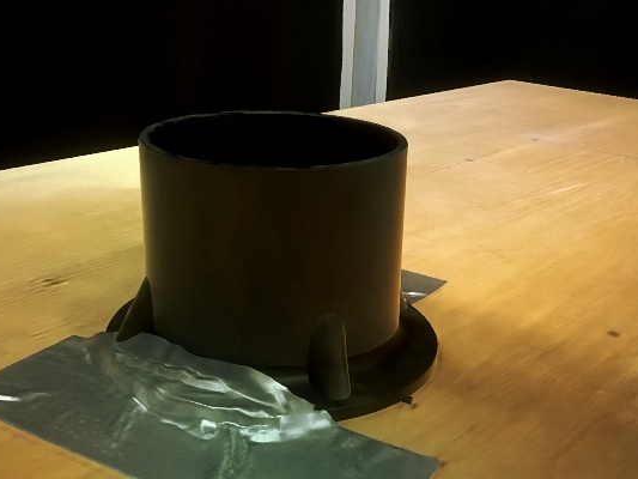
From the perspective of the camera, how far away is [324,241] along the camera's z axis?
231 millimetres

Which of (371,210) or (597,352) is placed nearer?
(371,210)

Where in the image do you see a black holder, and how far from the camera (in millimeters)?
(242, 280), 232 millimeters

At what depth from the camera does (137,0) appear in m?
0.782

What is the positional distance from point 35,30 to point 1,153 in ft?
0.355

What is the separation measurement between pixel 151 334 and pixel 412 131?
14.77 inches

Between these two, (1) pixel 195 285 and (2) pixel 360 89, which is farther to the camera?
(2) pixel 360 89

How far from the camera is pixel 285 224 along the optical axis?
0.744ft

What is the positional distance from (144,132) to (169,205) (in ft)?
0.108

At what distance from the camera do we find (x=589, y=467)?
0.220 m

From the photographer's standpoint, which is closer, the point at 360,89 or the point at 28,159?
the point at 28,159

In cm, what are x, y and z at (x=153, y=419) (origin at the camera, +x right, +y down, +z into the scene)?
(-4.3, 4.7, 23.0)

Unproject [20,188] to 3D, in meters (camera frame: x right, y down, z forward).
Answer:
(-0.145, -0.025, 0.424)

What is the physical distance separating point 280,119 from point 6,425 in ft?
0.431

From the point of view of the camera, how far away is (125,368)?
0.809ft

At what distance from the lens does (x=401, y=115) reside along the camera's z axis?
0.649 metres

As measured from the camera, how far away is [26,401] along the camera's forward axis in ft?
0.774

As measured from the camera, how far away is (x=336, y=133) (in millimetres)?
291
